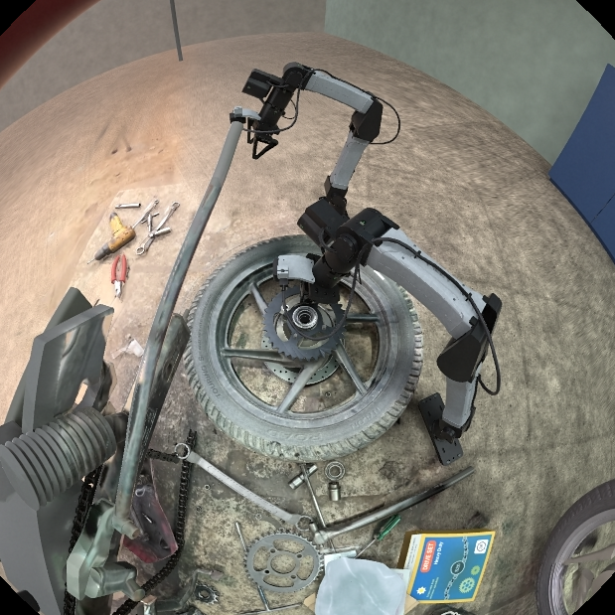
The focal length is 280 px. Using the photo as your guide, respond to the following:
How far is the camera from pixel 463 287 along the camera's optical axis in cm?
35.5

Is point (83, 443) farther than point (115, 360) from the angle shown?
No

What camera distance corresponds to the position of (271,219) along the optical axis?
99.2cm

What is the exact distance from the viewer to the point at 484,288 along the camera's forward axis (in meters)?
0.89

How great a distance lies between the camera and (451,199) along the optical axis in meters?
1.12

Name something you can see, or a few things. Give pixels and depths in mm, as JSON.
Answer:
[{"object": "grey sprocket", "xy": [290, 536], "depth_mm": 519}, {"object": "blue kit box", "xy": [465, 555], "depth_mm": 443}, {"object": "black sprocket", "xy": [268, 323], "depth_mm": 621}, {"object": "black drive chain", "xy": [168, 570], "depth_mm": 383}, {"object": "silver ring spanner", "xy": [237, 487], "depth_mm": 561}]

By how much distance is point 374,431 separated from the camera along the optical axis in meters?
0.55

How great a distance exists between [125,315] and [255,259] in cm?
47.6

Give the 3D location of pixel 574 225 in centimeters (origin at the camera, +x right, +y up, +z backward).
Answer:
(176.0, 53.9, -119.5)

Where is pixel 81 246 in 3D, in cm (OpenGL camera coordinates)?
(-97.1, 26.0, -91.7)

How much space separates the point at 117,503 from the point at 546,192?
7.781ft

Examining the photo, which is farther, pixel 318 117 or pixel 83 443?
pixel 318 117

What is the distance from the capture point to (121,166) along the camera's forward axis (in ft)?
3.93

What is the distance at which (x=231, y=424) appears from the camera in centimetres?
54.6

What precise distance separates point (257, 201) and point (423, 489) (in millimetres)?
1119

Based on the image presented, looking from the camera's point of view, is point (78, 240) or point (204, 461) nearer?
point (204, 461)

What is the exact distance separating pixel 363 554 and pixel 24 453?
731 millimetres

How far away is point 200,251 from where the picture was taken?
91.0 cm
